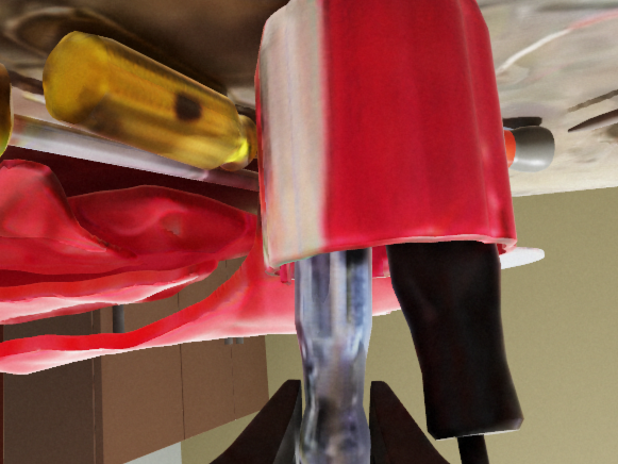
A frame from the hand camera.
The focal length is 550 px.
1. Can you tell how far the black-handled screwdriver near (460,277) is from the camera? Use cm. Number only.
9.3
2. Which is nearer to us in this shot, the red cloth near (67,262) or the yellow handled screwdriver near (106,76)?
yellow handled screwdriver
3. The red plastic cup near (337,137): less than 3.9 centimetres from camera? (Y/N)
N
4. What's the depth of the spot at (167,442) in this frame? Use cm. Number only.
142.9
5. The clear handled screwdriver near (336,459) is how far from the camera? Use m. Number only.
0.103
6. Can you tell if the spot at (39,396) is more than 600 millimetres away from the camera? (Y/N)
Y
